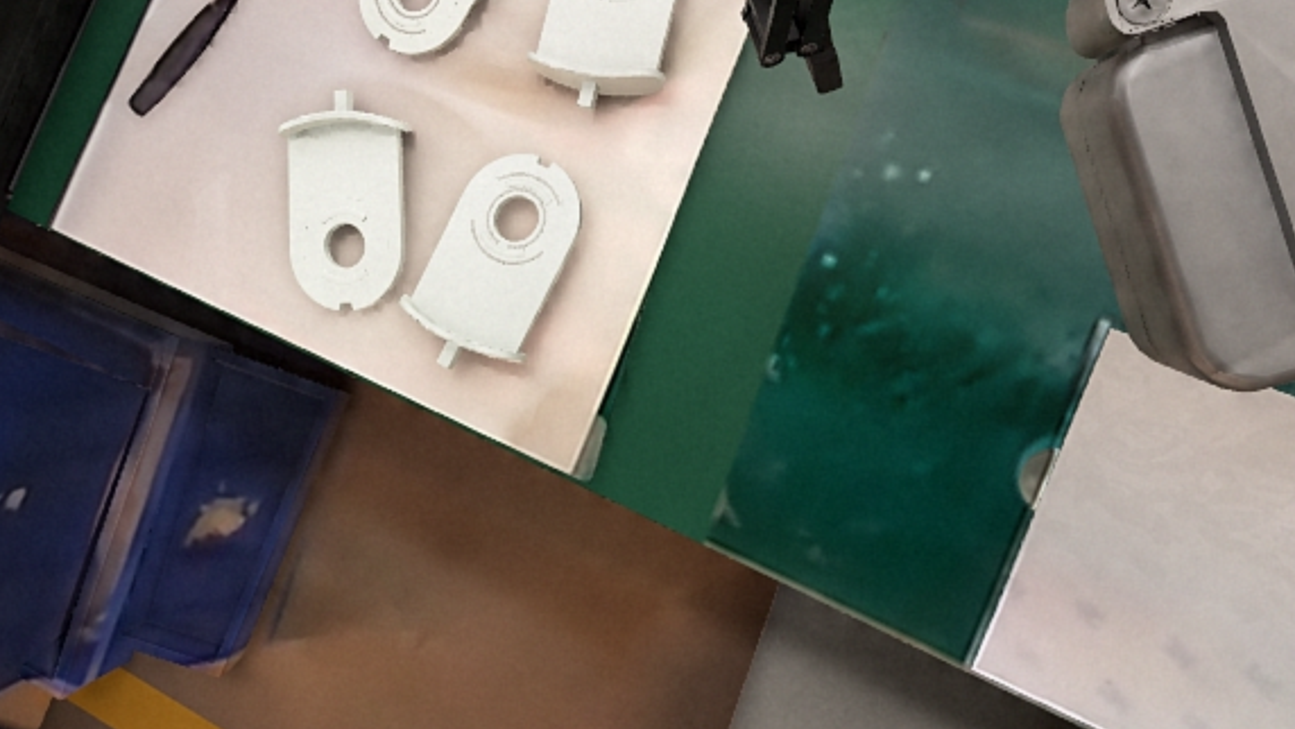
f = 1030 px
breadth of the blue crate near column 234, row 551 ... 0.6 ft
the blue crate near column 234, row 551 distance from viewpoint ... 4.1 ft
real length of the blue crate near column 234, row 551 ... 1.2 ft
